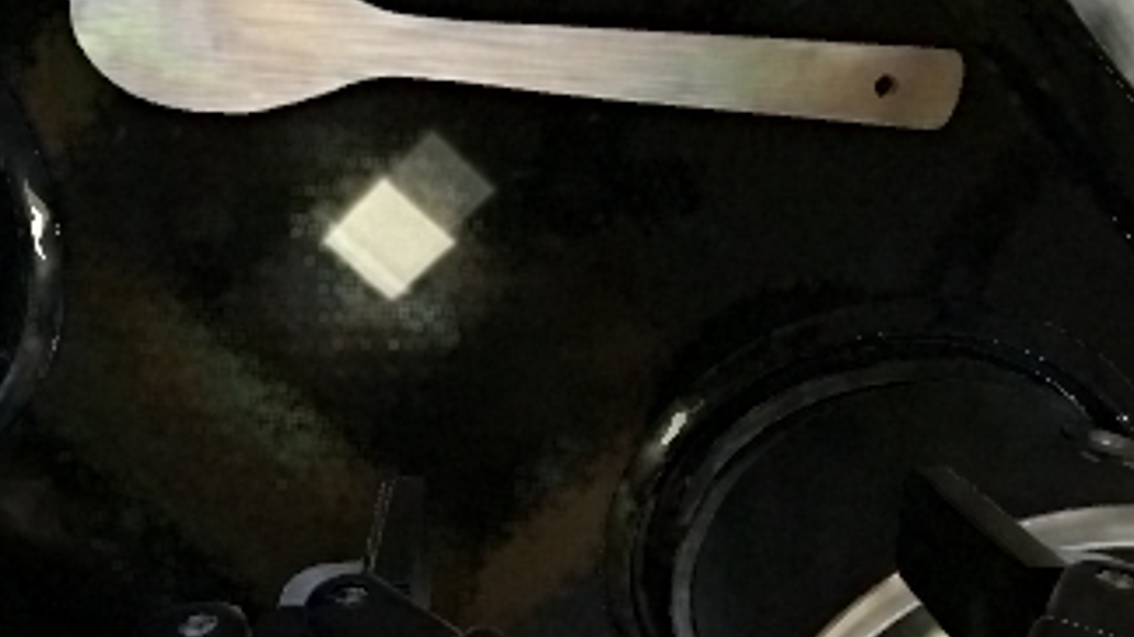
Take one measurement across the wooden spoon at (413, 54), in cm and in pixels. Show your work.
Actual size ~ 26.7 cm
Edge pixels: (70, 1), (840, 122)
Size in the image = sqrt((840 - 70)**2 + (122 - 1)**2) = 779 px
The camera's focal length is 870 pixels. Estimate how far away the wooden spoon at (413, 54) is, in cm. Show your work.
Distance = focal length * actual size / size in the image = 870 * 26.7 / 779 = 29.8 cm
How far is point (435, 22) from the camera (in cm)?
29.7
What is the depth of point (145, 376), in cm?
35.9
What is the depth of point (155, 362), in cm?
35.7
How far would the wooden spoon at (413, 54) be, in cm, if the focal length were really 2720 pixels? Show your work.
Distance = focal length * actual size / size in the image = 2720 * 26.7 / 779 = 93.2 cm
